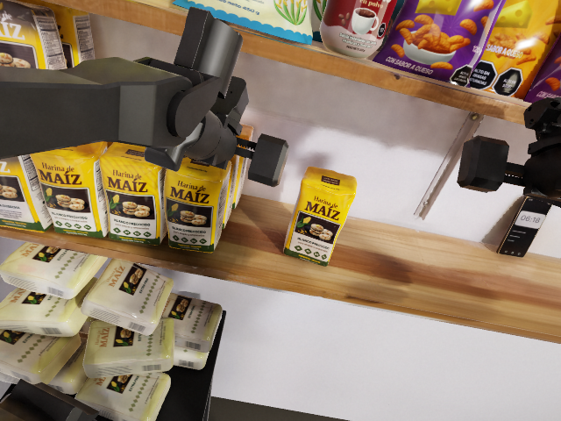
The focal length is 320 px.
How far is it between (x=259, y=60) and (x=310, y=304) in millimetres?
777

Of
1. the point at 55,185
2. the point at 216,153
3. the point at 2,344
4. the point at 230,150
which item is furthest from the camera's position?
the point at 2,344

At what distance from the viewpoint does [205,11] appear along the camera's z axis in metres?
0.280

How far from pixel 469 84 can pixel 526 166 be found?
5.85 inches

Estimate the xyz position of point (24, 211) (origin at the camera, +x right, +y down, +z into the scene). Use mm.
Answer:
(-467, 2, 578)

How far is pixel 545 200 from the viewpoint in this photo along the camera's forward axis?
1.402 ft

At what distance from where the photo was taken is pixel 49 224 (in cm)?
62.2

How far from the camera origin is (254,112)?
73.1cm

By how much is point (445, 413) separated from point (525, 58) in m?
1.543

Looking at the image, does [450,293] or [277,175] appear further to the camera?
[450,293]

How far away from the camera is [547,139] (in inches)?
13.75

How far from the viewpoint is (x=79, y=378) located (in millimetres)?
686

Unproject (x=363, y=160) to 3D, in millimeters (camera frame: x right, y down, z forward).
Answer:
(203, -122, 776)

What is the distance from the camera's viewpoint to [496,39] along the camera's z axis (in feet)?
1.411

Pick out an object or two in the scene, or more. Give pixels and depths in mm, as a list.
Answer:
- phone [525, 217]: 801 mm
- corn flour pack [118, 301]: 645 mm
- food pack [320, 224]: 619 mm

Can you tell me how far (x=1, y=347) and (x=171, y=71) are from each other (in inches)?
27.52

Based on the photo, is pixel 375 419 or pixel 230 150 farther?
pixel 375 419

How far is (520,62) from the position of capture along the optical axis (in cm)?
43.9
